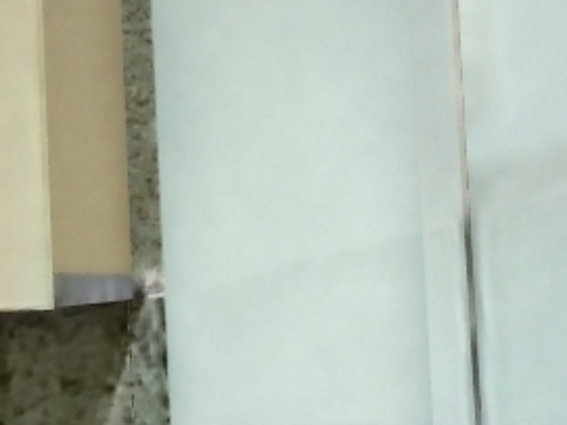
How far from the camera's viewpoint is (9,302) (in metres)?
0.677

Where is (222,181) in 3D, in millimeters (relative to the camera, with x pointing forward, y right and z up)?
(1000, -76, 38)

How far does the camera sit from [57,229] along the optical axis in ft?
2.351

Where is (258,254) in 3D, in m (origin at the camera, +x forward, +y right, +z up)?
(0.990, -0.031, -0.053)

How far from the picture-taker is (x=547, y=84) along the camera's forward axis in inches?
38.51

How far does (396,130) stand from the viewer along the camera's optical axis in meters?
0.994

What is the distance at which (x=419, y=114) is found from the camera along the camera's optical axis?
99.3 cm

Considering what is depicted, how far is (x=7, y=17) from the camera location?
69.6 centimetres

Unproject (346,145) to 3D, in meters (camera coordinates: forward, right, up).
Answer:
(0.996, 0.079, 0.083)

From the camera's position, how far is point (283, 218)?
99.2 cm

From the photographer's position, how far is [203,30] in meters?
1.017

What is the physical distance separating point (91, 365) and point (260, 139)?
35.0cm

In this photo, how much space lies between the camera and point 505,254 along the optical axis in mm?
963
